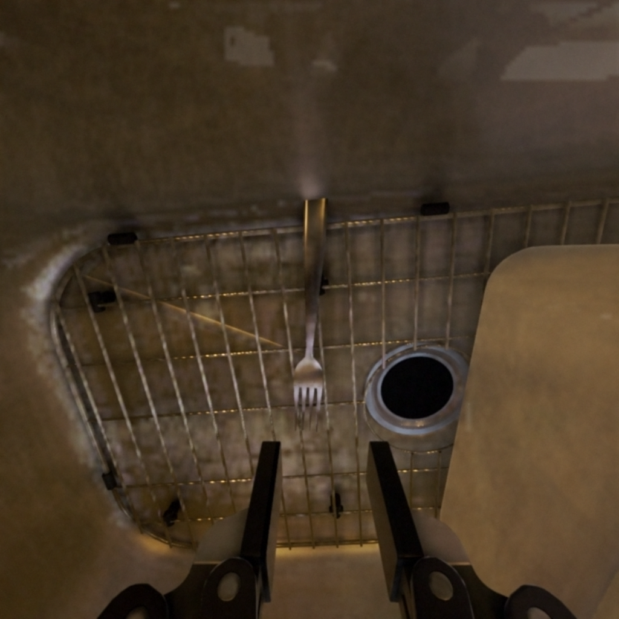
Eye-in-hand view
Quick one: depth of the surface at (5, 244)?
Looking through the camera, the surface at (5, 244) is about 19.8 cm away.

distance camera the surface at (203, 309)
The surface at (203, 309) is at a depth of 26.5 cm.

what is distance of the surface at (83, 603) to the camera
The camera sees the surface at (83, 603) at a depth of 27.1 cm.

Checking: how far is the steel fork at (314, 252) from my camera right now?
The distance from the camera to the steel fork at (314, 252) is 21.8 cm.

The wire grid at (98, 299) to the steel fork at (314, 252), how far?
Measured point to point, the wire grid at (98, 299) and the steel fork at (314, 252) are 18.6 cm apart.

